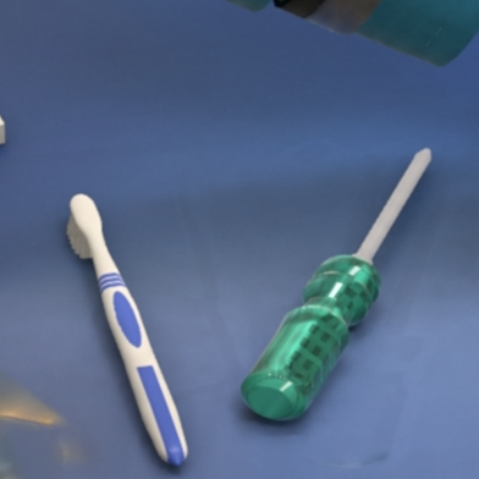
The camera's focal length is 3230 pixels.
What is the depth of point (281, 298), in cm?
122.1
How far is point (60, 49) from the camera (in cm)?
140.6
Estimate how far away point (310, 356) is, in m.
1.154
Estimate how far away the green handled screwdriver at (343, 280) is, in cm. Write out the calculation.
Real size ~ 2.4 cm
Edge pixels: (320, 266), (374, 301)
Size in the image = sqrt((374 - 320)**2 + (301 - 266)**2) = 64 px
Distance from the camera = focal length * real size / size in the image = 3230 * 2.4 / 64 = 121.1 cm
